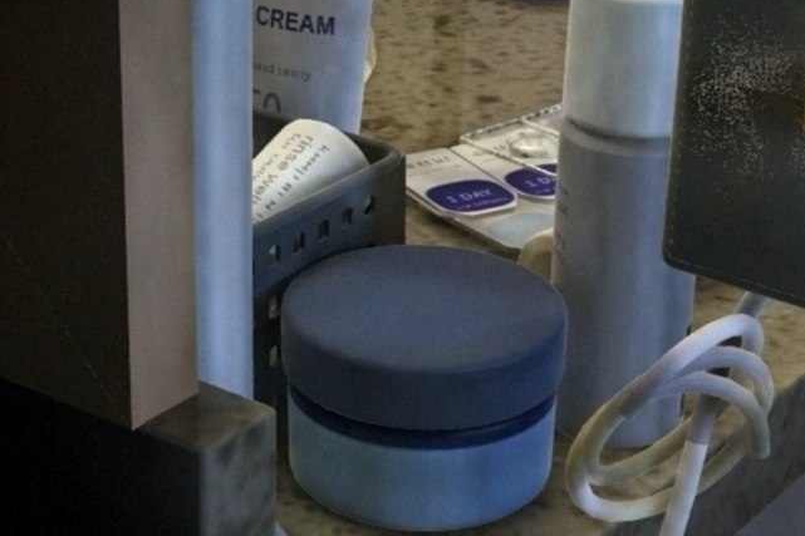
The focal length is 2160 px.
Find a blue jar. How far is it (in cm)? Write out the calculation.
Pixel: (447, 337)
Opposite edges: (287, 387), (557, 387)
Span in pixels = 557 - 287 = 270 px
True span ~ 6.4 cm
Depth = focal length * true span / span in pixels = 2160 * 6.4 / 270 = 51.2 cm
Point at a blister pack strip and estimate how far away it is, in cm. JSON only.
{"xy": [525, 139], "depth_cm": 71.8}
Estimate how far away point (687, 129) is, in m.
0.302
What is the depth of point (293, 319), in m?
0.509
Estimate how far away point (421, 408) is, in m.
0.494
